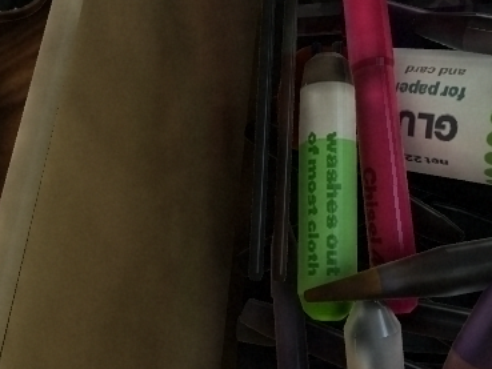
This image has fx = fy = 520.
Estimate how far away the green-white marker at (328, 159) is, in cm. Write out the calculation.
Actual size ≈ 3.7 cm
Opposite edges: (328, 51), (328, 239)
Apparent size = 239 − 51 = 188 px
Distance = focal length × actual size ÷ apparent size = 520 × 3.7 ÷ 188 = 10.2 cm
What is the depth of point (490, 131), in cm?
10.0
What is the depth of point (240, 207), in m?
0.163
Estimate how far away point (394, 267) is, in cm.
9.1
